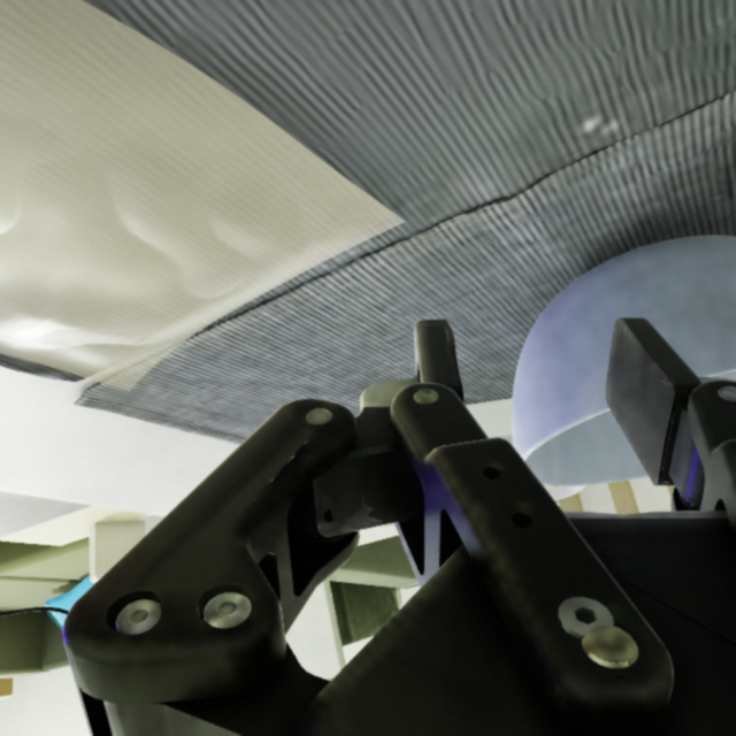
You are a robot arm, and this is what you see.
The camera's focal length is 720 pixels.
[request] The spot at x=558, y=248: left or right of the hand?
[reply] right
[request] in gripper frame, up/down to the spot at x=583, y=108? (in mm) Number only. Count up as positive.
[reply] 46
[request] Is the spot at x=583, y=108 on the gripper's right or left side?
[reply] right
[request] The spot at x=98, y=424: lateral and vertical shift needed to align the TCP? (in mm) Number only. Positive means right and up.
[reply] -185, -125
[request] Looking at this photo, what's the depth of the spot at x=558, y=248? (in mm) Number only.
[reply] 293
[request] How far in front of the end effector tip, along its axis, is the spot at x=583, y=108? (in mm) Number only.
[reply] 77
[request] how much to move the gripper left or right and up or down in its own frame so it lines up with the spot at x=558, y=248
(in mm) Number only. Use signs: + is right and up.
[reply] 37, -13
